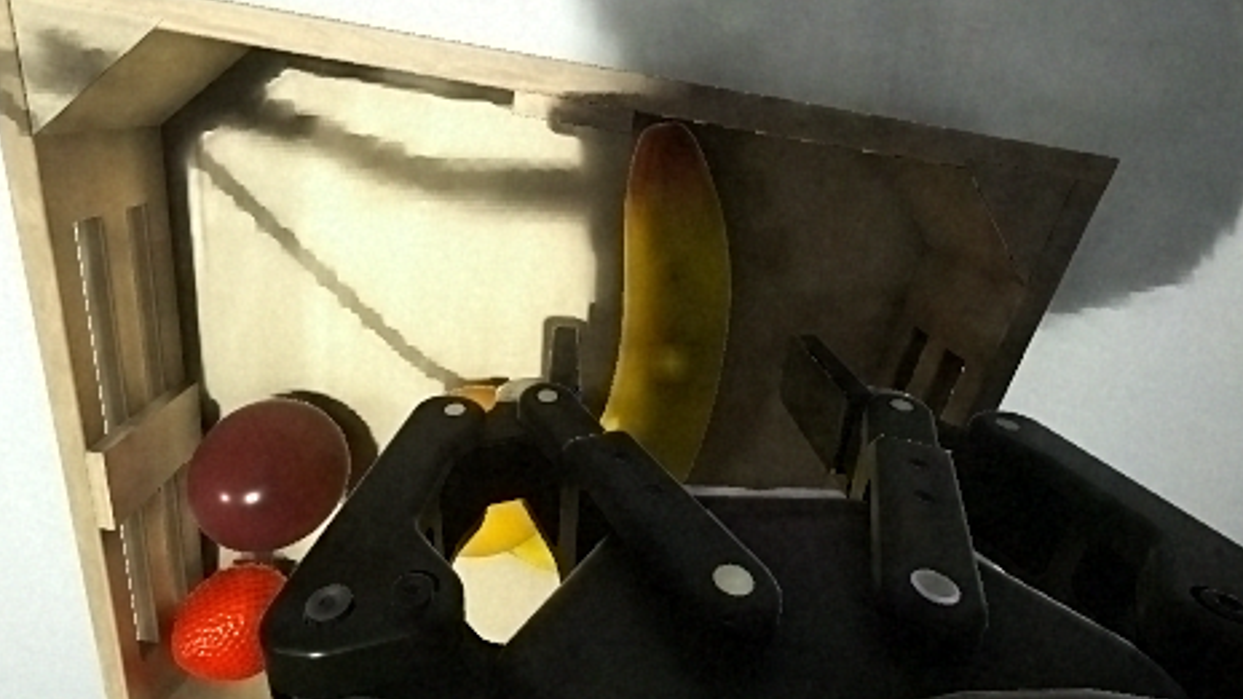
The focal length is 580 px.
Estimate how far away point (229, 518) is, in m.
0.19
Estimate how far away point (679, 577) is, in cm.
7.3
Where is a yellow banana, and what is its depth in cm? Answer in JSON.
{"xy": [660, 207], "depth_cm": 16.9}
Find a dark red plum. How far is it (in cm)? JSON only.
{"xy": [261, 445], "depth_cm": 19.4}
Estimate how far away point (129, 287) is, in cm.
18.8
